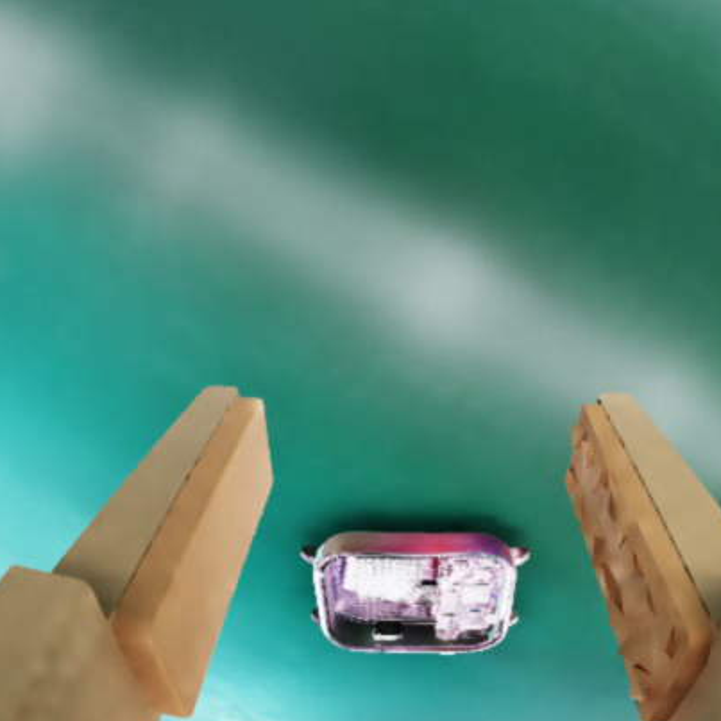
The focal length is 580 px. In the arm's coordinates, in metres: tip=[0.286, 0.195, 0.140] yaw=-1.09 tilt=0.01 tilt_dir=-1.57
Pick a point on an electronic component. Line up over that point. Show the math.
Electronic component: pixel (399, 607)
Spot straight below the gripper: (418, 318)
Offset right in the picture ~ -0.003 m
Offset up in the picture ~ -0.074 m
Picture right, in the arm's axes = (cos(yaw), sin(yaw)) = (cos(-1.09), sin(-1.09)) = (0.462, -0.887)
Picture up, in the arm's axes = (-sin(yaw), cos(yaw)) = (0.887, 0.462)
Move = offset right * picture right + offset up * picture up = -0.003 * (0.462, -0.887) + (-0.074) * (0.887, 0.462) = (-0.067, -0.032) m
New position = tip + move = (0.286, 0.195) + (-0.067, -0.032) = (0.219, 0.163) m
Length of the move = sqrt((-0.067)**2 + (-0.032)**2) = 0.074 m
Lined up before the move (within 0.02 m)? 0.074 >= 0.02, so no
